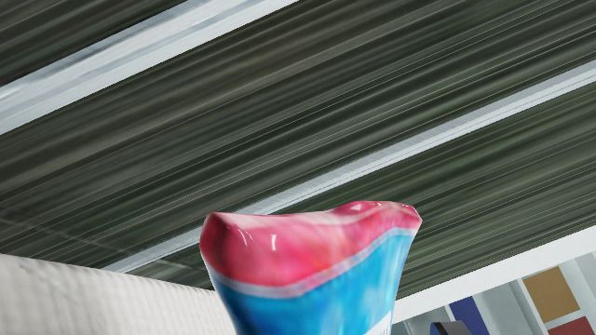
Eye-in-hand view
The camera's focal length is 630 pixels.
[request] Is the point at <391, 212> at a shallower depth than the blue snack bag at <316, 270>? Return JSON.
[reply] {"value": false}
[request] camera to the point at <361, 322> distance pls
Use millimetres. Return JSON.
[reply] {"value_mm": 200}
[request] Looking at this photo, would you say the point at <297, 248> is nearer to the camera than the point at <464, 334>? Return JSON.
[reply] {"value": false}
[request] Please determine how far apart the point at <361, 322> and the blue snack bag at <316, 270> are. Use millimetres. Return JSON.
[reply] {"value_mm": 44}
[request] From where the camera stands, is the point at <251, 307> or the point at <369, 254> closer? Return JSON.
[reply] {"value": "point at <251, 307>"}
